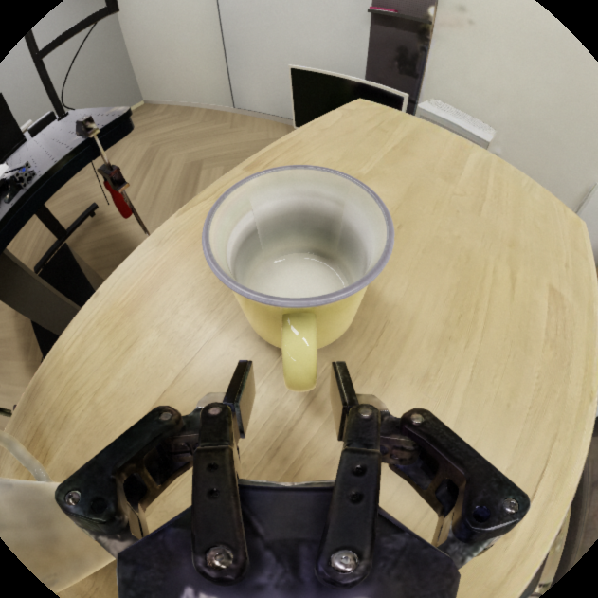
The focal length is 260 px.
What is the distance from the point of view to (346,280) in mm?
195

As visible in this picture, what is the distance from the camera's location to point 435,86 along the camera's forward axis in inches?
34.46

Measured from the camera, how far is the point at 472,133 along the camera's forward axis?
0.732 m

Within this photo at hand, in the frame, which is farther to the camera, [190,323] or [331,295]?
[190,323]

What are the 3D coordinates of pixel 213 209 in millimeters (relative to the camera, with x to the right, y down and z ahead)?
(-45, -47, 129)

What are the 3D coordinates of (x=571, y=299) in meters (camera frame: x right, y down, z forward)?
(0.326, -0.001, 0.193)

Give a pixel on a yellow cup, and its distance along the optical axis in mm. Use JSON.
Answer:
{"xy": [315, 220], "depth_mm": 177}

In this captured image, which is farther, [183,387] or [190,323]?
[190,323]

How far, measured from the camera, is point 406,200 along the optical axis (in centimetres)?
25.5

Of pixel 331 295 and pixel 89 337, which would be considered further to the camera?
pixel 89 337

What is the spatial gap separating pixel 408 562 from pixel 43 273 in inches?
41.01

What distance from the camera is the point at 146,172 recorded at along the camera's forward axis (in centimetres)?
145.5

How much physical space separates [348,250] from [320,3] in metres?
1.650

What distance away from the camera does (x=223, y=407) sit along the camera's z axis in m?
0.090

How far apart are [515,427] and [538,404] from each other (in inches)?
1.47

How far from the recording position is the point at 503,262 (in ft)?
0.709

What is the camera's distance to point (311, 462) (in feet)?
0.478

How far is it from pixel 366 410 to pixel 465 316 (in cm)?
15.6
